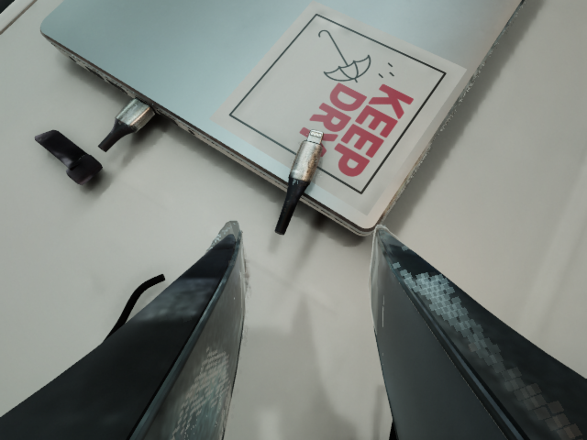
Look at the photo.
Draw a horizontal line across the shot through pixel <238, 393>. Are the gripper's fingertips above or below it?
above
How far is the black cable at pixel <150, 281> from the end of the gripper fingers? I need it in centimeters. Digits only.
9.4
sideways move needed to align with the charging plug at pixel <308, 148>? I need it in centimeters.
0.3 to the right
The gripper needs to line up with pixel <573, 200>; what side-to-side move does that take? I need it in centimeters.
12.9 to the right
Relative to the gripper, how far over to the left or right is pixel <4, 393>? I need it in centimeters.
13.6 to the left
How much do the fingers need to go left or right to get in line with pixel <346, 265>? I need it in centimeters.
2.2 to the right
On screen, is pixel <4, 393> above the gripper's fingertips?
no
